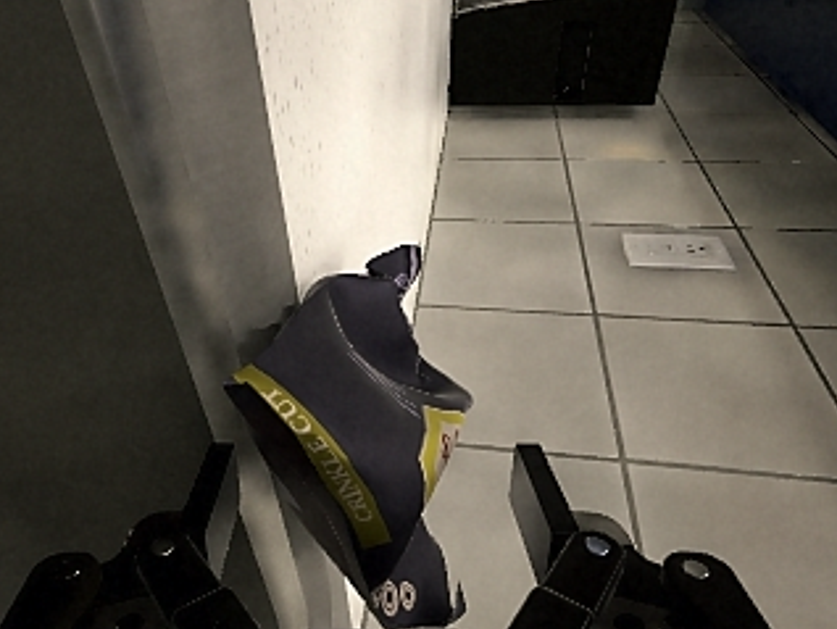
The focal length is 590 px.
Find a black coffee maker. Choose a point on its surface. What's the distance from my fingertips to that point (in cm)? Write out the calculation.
Where the fingertips would meet: pixel (374, 450), depth ~ 18.6 cm
Black coffee maker: pixel (622, 38), depth ~ 98.5 cm
Forward = object depth - fingertip depth = 98.5 - 18.6 = 79.9 cm
Right of the fingertips ~ 43.0 cm
Down from the fingertips ~ -52.6 cm
Total distance = sqrt(forward**2 + right**2 + down**2) = sqrt(79.9**2 + 43.0**2 + (-52.6)**2) = 104.9 cm
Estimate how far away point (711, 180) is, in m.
0.88
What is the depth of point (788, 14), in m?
1.13
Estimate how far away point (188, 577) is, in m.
0.12
